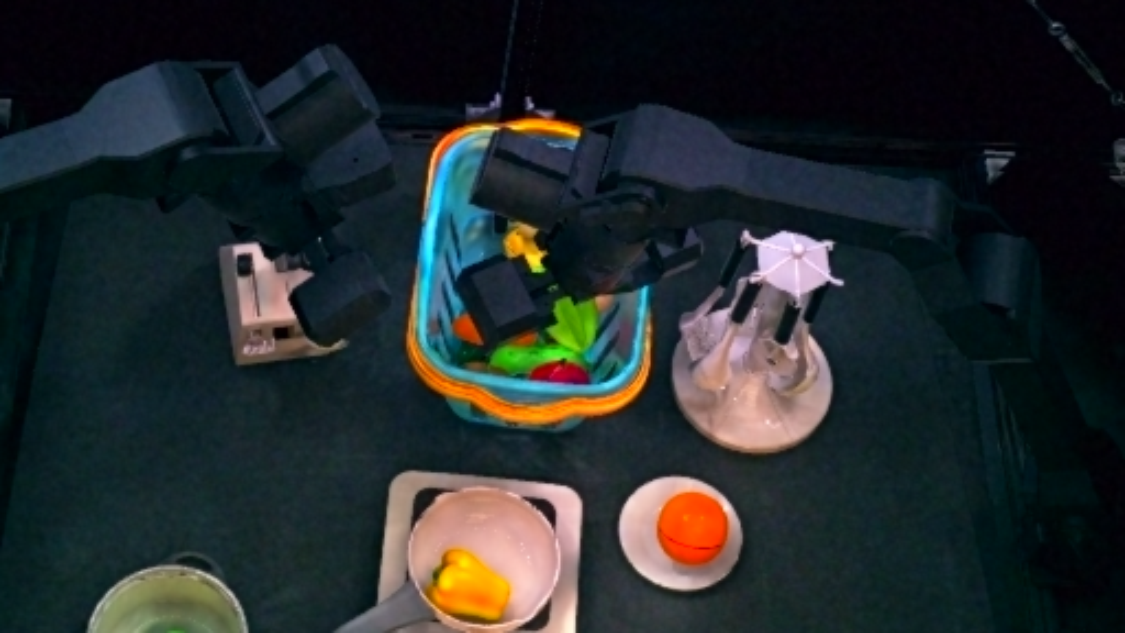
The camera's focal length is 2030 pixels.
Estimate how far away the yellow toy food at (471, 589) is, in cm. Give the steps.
Physical size ~ 5.9 cm
Edge pixels: (434, 571), (504, 606)
Size in pixels = sqrt((504 - 434)**2 + (606 - 571)**2) = 78 px
Distance from the camera = focal length * physical size / size in pixels = 2030 * 5.9 / 78 = 153.6 cm
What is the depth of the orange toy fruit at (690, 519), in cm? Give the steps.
Physical size ~ 5.4 cm
Edge pixels: (659, 519), (727, 519)
Size in pixels = 727 - 659 = 68 px
Distance from the camera = focal length * physical size / size in pixels = 2030 * 5.4 / 68 = 161.2 cm
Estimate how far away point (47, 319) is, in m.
1.691
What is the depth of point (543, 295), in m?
1.496
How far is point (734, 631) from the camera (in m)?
1.619
